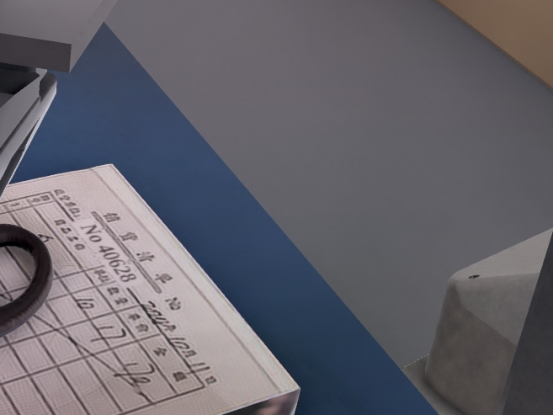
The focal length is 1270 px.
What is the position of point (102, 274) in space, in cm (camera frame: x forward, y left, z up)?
(37.8, 5.2, -2.0)

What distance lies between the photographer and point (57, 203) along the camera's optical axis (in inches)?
16.04

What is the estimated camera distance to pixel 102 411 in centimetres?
33.1

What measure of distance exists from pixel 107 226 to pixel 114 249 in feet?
0.041

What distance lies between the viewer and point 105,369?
1.128ft

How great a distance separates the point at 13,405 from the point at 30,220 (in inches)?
3.27

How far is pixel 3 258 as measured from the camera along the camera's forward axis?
1.247ft

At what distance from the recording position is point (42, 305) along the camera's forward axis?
36.3 centimetres

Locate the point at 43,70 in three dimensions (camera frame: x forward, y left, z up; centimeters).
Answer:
(30.4, 5.6, 3.3)

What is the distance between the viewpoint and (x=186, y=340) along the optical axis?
0.357 m

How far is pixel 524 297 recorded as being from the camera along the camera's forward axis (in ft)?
3.469

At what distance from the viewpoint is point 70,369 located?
1.124 ft

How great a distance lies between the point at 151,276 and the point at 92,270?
1.8 cm

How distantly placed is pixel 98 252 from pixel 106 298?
2.2 cm

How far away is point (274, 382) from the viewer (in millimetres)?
347

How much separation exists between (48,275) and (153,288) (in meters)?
0.031

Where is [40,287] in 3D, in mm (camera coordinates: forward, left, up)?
(362, 67, -23)

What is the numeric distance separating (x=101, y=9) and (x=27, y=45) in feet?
0.112
